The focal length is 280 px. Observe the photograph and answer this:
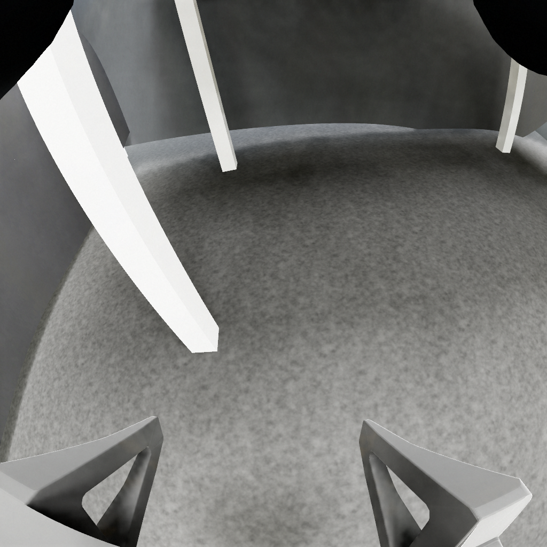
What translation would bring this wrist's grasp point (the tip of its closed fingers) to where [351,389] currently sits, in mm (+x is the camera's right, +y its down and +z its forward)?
(105, 77, 222)

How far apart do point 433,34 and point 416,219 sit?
2.222 ft

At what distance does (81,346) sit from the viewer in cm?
43.4

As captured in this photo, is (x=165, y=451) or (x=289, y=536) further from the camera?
(x=165, y=451)

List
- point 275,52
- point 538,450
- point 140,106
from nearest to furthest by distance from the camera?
point 538,450, point 275,52, point 140,106

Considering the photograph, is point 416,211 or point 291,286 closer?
point 291,286

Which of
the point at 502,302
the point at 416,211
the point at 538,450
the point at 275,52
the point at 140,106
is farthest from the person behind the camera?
the point at 140,106

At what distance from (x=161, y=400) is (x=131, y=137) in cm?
86.5

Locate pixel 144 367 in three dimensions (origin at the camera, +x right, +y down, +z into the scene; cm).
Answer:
(-20.0, 14.6, 39.3)

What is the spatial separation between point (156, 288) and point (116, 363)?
0.22 metres

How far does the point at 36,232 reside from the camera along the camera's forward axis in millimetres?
470

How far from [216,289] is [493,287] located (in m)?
0.48

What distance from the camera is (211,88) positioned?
57.2cm

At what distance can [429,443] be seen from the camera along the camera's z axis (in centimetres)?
26.3

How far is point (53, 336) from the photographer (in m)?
0.46

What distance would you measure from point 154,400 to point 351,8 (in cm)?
101.9

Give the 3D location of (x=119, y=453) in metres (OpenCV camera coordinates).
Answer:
(-0.052, 0.061, 0.072)

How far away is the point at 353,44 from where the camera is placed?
24.04 inches

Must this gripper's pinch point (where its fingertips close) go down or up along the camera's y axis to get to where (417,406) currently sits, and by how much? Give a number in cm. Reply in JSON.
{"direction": "down", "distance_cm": 9.7}

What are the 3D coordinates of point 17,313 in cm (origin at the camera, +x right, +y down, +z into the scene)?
(-50.7, 8.0, 39.5)

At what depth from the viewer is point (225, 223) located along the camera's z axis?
591 mm

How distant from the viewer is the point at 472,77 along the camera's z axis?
0.66 m

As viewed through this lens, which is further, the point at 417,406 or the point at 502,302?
the point at 502,302

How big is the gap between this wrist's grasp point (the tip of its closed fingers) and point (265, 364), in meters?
0.27

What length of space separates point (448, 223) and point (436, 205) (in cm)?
5.8

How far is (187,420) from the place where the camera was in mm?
332

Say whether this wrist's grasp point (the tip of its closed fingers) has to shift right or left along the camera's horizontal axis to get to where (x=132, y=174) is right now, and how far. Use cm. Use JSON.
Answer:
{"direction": "left", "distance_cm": 11.9}
